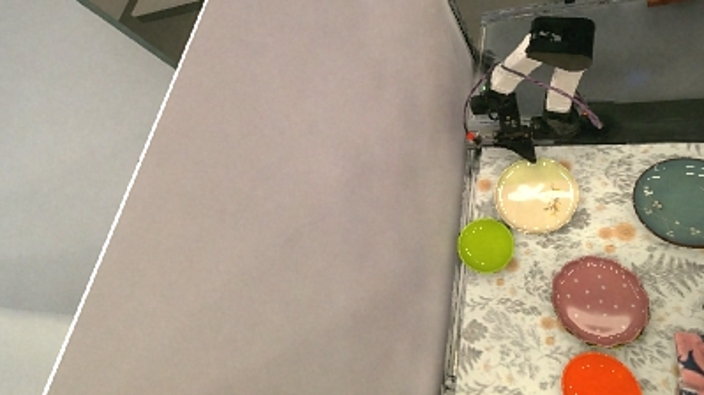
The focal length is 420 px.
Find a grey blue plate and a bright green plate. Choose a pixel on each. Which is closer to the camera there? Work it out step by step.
Grey blue plate: pixel (694, 198), depth ~ 96.5 cm
Bright green plate: pixel (489, 242), depth ~ 115.3 cm
Compare the depths: 96.5 < 115.3
Closer: grey blue plate
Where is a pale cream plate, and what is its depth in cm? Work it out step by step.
Location: (533, 205)
Opposite edges: (536, 164), (536, 232)
Span in pixels = 232 - 164 = 68 px
Physical span ~ 18.9 cm
Distance = focal length * physical span / span in pixels = 420 * 18.9 / 68 = 116.7 cm
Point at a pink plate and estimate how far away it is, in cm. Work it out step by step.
Location: (586, 302)
Opposite edges: (572, 333), (627, 269)
Span in pixels = sqrt((627 - 572)**2 + (333 - 269)**2) = 84 px
Physical span ~ 19.1 cm
Distance = focal length * physical span / span in pixels = 420 * 19.1 / 84 = 95.5 cm
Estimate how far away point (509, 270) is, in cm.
110.7
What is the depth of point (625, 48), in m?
1.21
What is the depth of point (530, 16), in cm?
140.4
